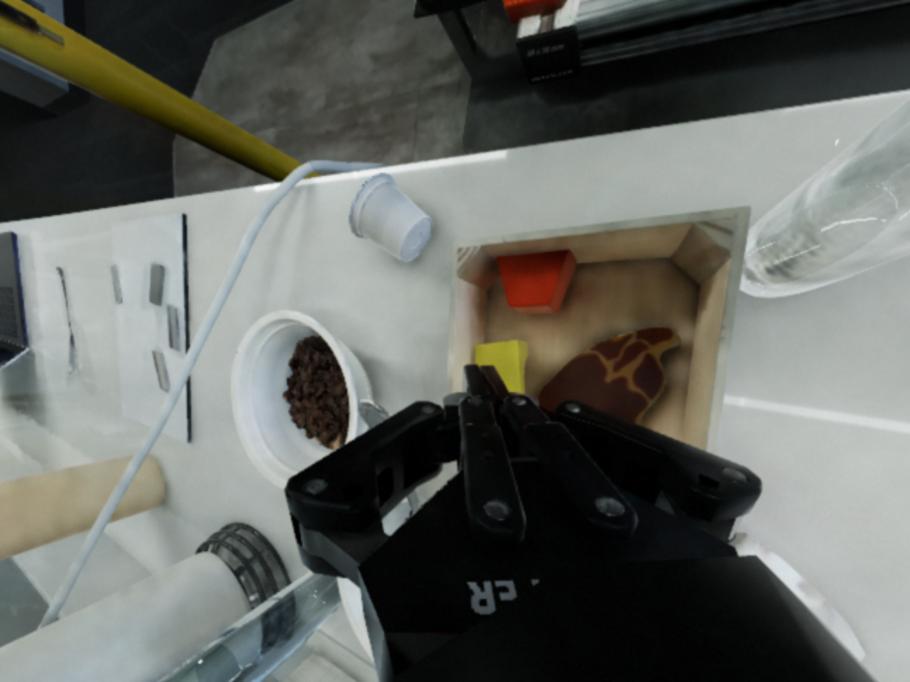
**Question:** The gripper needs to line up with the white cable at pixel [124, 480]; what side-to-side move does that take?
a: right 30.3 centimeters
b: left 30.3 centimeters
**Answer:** b

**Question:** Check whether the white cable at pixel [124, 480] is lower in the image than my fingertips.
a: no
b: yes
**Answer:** b

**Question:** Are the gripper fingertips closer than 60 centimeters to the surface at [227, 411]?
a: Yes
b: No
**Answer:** a

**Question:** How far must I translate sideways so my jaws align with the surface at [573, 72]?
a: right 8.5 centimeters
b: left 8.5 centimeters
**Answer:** a

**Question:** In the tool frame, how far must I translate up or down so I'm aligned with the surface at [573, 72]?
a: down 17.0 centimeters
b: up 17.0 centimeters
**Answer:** b

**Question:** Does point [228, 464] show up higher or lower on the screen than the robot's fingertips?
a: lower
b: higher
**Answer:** a

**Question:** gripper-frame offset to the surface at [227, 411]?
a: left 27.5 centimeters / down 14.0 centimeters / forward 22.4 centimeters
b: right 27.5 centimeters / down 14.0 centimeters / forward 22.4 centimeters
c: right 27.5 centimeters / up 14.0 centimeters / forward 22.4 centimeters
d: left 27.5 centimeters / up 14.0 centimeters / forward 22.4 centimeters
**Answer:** a

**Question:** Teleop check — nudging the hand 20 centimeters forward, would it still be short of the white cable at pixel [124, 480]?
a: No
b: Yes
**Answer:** a

